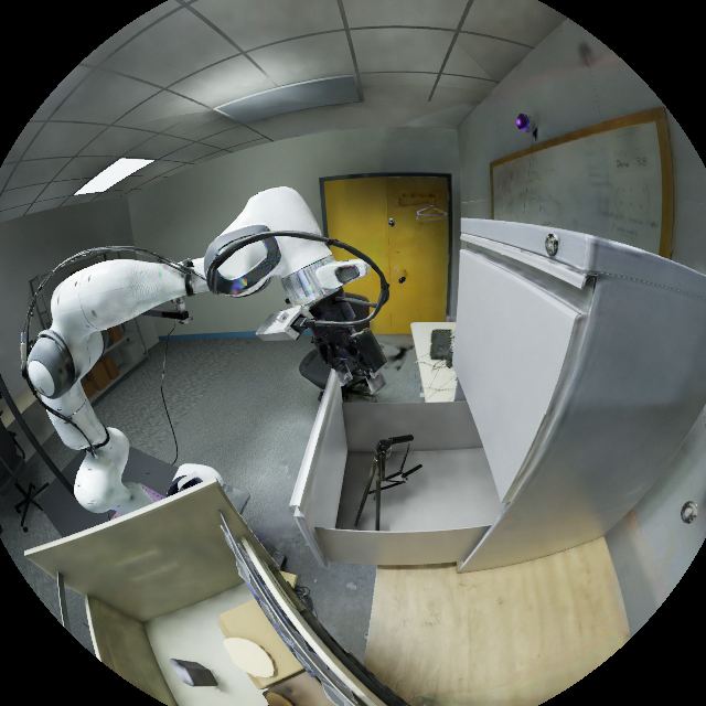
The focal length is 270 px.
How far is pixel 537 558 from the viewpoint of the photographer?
0.43 metres

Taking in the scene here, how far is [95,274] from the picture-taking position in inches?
10.53

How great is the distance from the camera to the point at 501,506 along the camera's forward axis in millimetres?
547

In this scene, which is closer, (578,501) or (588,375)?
(588,375)

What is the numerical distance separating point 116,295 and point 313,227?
0.31 metres

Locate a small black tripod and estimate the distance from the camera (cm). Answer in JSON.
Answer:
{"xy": [380, 461], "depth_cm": 51.2}

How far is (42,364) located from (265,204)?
17.30 inches

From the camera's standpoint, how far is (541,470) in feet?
0.86

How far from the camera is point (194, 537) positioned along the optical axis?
0.27 meters

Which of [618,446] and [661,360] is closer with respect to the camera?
[661,360]

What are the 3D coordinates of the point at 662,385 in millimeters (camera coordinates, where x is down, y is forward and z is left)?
(42, 188, -398)

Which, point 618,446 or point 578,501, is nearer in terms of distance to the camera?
point 618,446

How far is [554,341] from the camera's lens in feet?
0.68

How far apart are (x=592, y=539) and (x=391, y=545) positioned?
1.971 feet

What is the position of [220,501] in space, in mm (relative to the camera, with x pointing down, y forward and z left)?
(184, 279, 165)

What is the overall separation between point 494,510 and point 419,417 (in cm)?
32.2

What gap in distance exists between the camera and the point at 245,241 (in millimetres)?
228

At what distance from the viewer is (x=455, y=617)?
363 mm
